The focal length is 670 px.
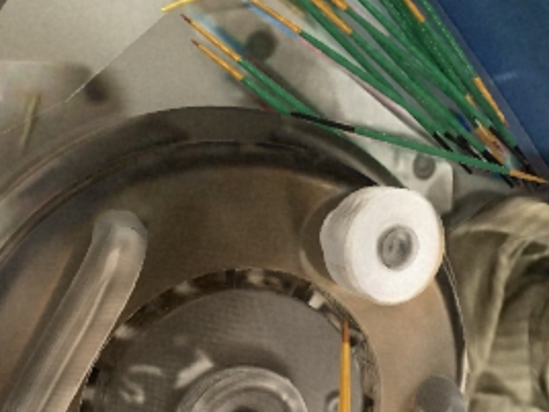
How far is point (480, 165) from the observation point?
34.4 centimetres

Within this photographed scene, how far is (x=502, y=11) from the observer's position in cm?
30.5

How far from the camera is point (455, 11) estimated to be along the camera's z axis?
33.7 cm

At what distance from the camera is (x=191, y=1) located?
0.288m

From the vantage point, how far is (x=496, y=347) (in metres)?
0.303

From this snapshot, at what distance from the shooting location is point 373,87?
1.057 feet

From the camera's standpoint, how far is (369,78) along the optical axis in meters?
0.319

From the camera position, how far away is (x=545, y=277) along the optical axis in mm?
331
